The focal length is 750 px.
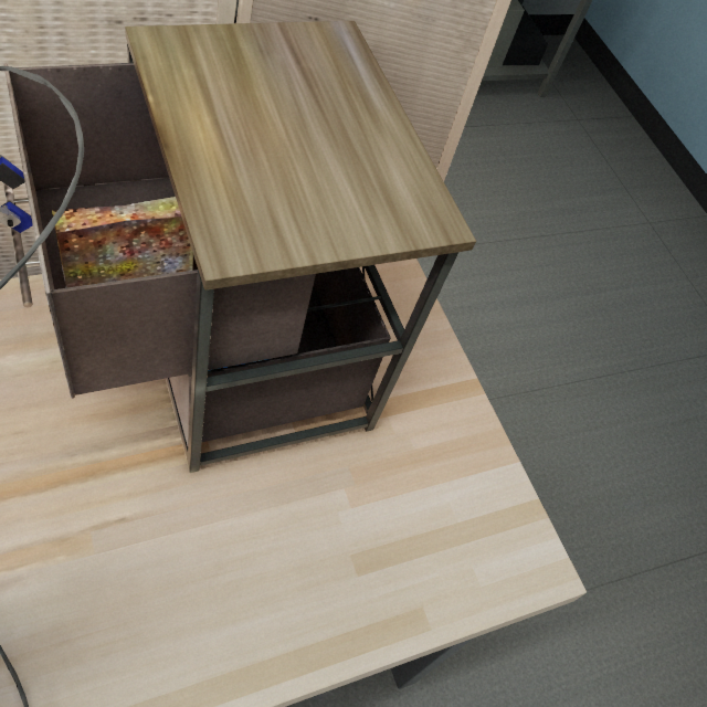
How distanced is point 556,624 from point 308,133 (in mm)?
1516

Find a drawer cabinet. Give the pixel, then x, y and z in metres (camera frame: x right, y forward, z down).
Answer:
(319,146), at (-0.039, 0.865, -0.239)

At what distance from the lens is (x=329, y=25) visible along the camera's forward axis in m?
1.000

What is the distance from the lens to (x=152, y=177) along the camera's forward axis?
1.081 meters

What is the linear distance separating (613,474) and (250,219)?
1741 mm

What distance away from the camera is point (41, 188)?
3.376ft

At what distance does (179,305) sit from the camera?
0.799m

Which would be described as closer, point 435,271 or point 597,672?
point 435,271

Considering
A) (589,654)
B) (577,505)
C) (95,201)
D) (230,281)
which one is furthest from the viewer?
(577,505)

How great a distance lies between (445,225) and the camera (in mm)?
834

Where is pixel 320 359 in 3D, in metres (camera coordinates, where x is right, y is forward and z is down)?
(-0.042, 0.976, 0.008)

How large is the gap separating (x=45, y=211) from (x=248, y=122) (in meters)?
0.338

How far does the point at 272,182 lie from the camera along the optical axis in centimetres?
81.7

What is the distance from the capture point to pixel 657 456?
2.272m

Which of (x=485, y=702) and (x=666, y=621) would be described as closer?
(x=485, y=702)

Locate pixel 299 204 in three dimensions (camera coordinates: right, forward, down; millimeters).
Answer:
(-58, 807, -160)

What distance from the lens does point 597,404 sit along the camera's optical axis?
92.04 inches

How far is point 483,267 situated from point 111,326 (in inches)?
76.32
